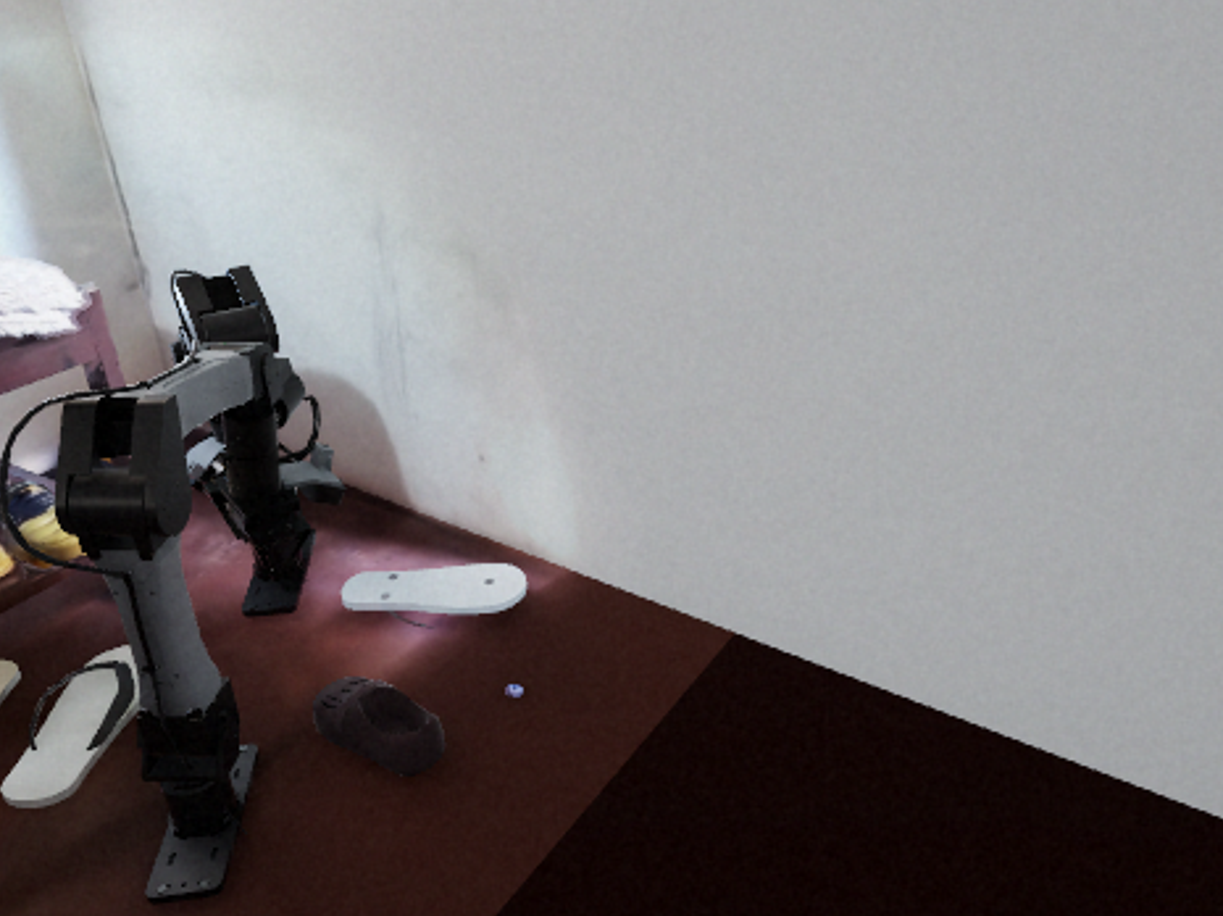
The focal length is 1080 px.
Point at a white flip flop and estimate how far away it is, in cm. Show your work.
Position in the image: (485, 593)
Edge pixels: (341, 602), (525, 589)
Size in pixels = √((525 - 341)² + (602 - 589)²) = 184 px
True size ≈ 24.0 cm
Depth = focal length × true size / size in pixels = 1080 × 24.0 / 184 = 140.9 cm
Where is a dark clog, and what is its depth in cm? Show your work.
Position in the image: (356, 701)
Edge pixels: (363, 757), (396, 688)
Size in pixels = √((396 - 363)² + (757 - 688)²) = 76 px
True size ≈ 8.2 cm
Depth = focal length × true size / size in pixels = 1080 × 8.2 / 76 = 116.5 cm
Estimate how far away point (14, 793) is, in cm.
115.4
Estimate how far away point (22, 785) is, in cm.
116.4
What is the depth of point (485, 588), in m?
1.45
